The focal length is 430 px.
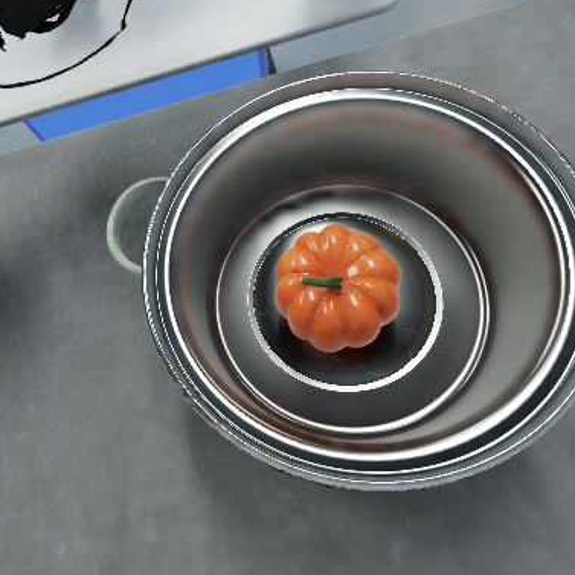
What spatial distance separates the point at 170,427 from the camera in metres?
0.34

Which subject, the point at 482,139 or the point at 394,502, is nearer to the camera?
the point at 482,139

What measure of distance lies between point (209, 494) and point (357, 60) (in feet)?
1.40

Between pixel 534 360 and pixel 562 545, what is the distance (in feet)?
0.54

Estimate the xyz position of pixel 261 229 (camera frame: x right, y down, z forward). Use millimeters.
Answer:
(-23, -46, 344)

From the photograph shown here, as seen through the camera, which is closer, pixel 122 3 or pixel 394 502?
pixel 394 502

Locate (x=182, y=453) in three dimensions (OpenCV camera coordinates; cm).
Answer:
(-8.6, 13.2, 33.7)

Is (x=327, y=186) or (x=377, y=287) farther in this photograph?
(x=327, y=186)

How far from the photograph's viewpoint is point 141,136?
1.438 feet

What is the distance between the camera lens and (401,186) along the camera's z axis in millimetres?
346

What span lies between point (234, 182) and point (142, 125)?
0.21 meters

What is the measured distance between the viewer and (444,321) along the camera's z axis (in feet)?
1.04

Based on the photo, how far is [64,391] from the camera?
0.35 m

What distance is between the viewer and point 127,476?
1.089ft

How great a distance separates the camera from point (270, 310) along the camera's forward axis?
0.32 meters

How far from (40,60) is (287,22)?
0.966ft

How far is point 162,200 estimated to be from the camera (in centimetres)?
25.6
